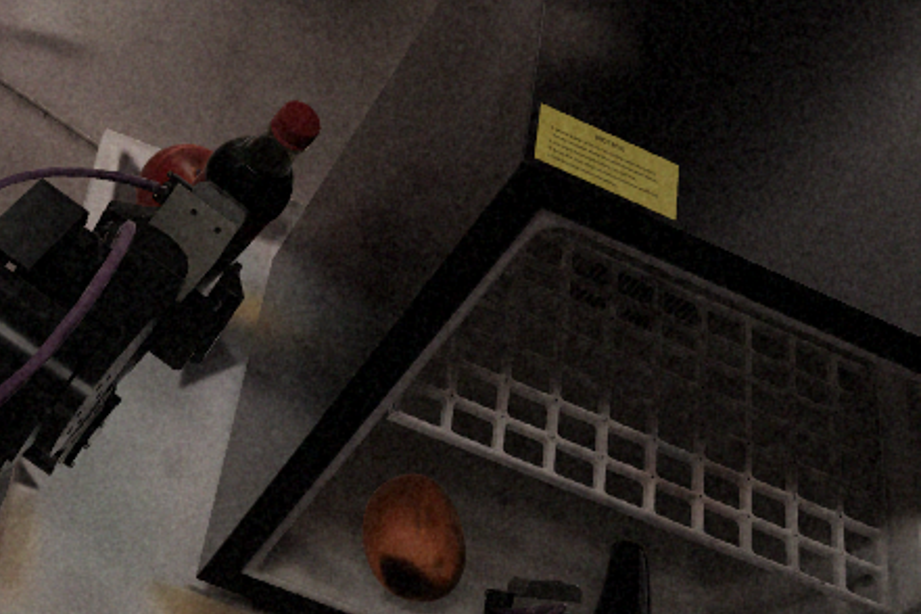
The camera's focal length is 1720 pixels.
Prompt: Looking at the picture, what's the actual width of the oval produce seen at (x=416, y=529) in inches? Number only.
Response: 2.8

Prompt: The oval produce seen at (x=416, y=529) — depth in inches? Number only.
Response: 46.9

